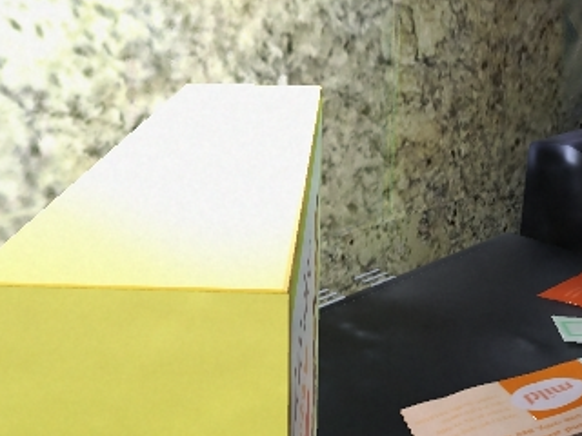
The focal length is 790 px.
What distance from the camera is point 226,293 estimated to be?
86mm

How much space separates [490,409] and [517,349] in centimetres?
6.9

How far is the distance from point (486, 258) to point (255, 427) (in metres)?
0.456

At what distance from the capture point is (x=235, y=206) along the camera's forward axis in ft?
0.375

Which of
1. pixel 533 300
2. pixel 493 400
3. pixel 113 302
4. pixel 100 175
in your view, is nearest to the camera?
pixel 113 302

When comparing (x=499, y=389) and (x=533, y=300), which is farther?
(x=533, y=300)

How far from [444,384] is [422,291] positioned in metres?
0.106

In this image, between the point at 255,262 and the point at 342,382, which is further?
the point at 342,382

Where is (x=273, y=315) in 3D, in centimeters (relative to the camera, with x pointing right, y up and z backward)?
(-0.2, -1.1, -8.7)

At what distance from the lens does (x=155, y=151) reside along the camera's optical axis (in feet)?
0.472

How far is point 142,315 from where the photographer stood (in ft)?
0.288

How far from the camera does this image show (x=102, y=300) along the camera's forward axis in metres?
0.088

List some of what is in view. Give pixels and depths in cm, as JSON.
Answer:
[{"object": "packet", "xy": [491, 415], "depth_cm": 34.4}]

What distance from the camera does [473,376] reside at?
0.383m

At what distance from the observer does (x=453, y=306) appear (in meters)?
0.458

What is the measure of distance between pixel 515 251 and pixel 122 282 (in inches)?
19.03

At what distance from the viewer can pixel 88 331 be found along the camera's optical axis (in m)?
0.089

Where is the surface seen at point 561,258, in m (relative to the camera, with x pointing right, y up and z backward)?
(0.182, -0.028, -0.527)
